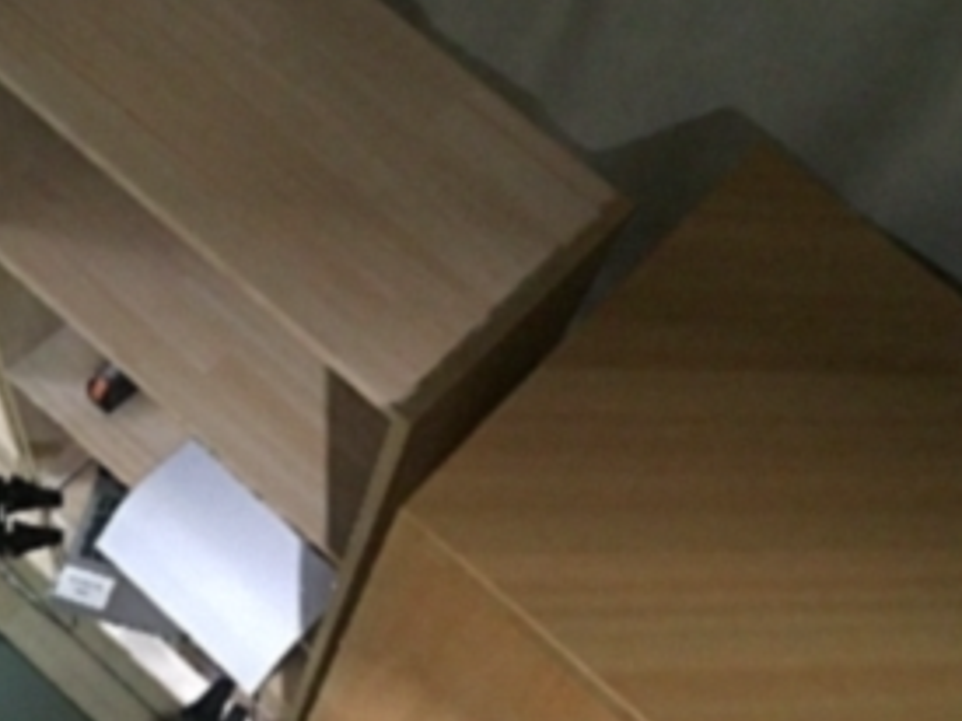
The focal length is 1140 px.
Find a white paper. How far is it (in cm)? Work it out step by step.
Position in the image: (271, 579)
Endpoints: (140, 485), (297, 637)
Span in the image = √((297 − 140)² + (637 − 485)²) = 219 px
Real span ≈ 29.2 cm
Distance = focal length × real span ÷ span in the image = 1140 × 29.2 ÷ 219 = 152.0 cm
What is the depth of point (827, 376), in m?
0.81
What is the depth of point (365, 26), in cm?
99.4
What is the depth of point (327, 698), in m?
1.16
